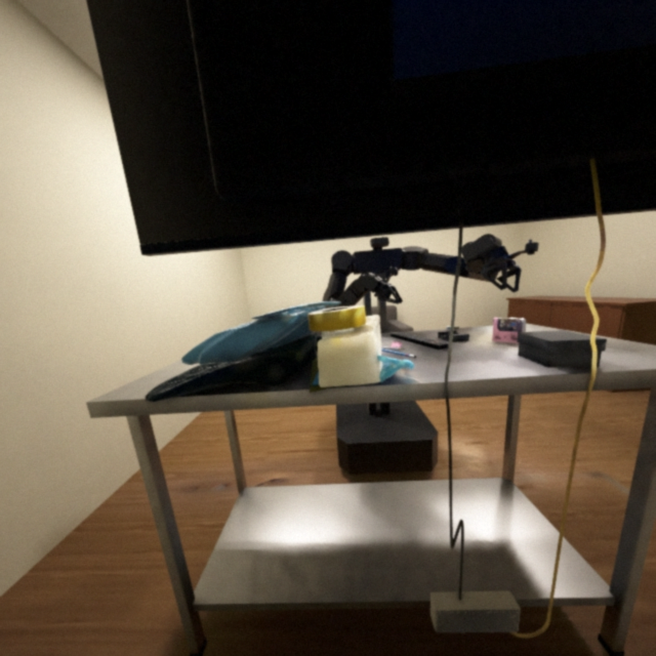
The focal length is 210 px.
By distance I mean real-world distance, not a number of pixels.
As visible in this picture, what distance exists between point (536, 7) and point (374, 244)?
2.539 ft

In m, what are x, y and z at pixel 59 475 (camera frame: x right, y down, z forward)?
(-1.349, 0.740, 1.045)

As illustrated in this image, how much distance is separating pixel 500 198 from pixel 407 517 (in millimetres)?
1111

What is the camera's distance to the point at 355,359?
16.66 inches

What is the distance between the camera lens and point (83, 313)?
1.190 meters

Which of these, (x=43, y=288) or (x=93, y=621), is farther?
(x=43, y=288)

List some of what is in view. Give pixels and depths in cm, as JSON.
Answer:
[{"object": "grey cable", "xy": [453, 312], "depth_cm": 40.8}, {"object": "black cloth", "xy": [297, 355], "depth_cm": 54.2}, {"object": "yellow cable", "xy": [557, 564], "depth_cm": 50.9}, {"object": "black tv remote", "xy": [414, 340], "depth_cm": 72.5}, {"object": "blue plastic bag", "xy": [394, 365], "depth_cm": 42.6}]

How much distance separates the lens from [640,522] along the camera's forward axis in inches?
20.76

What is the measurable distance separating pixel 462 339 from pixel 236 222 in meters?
0.763

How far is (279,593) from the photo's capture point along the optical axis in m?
0.649

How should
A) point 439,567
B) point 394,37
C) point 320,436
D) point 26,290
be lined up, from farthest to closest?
point 320,436 → point 26,290 → point 439,567 → point 394,37

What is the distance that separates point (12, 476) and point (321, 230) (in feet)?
5.430

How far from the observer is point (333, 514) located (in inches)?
34.20

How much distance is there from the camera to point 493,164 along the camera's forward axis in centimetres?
39.3

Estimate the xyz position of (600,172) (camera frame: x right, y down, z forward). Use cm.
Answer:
(56.1, -32.0, 42.8)

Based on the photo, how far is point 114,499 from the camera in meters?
1.232

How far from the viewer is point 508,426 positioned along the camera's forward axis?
0.924 meters

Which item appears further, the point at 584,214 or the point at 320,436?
the point at 320,436
